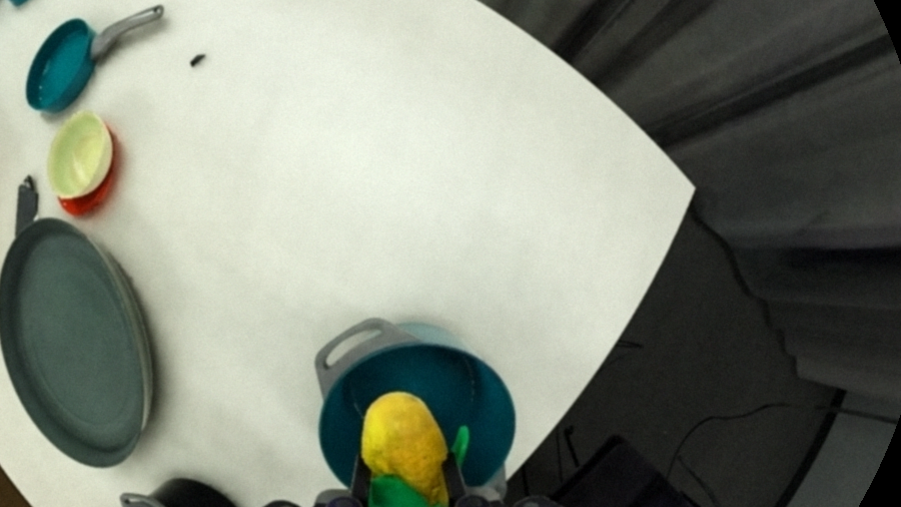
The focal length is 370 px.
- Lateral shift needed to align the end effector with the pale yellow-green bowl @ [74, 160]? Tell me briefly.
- For the pale yellow-green bowl @ [74, 160]: 32.1 centimeters left.
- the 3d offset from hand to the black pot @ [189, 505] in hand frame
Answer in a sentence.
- You'd move 18.1 centimeters left, 11.8 centimeters down and 8.4 centimeters forward.
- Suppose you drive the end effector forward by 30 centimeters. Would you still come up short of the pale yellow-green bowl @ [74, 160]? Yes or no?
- No
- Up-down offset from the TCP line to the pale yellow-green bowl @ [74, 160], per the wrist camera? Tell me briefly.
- Looks like 18.6 centimeters up.
